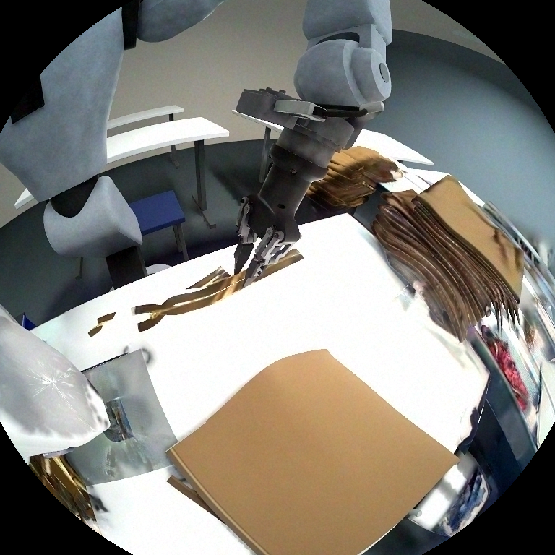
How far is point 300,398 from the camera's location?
25.0cm

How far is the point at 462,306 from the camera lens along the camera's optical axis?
31.2 centimetres

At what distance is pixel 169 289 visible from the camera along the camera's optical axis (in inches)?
13.51

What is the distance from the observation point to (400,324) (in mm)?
356

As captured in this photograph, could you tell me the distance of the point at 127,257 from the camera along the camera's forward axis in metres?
0.63

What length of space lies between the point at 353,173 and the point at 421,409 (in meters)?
0.84

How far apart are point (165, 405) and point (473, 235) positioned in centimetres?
64.8

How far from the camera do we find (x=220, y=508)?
146 mm

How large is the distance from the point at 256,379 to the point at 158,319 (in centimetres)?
15.5

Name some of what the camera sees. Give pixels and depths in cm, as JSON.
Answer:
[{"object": "brown fabric panel", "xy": [305, 439], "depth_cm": 21.6}, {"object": "stool", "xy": [165, 217], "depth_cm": 88.0}, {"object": "brown strip", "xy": [221, 295], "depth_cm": 30.2}]

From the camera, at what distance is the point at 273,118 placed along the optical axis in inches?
5.40

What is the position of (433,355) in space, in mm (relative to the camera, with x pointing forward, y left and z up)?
(326, -305, -152)

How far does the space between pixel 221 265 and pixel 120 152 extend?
3.217ft

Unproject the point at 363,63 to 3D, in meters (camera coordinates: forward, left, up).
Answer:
(0.109, -0.074, 0.184)

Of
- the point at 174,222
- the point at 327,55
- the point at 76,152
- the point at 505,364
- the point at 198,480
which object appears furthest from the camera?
the point at 174,222

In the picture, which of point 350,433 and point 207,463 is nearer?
point 207,463

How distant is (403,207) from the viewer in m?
0.42

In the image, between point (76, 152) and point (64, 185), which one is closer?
point (76, 152)
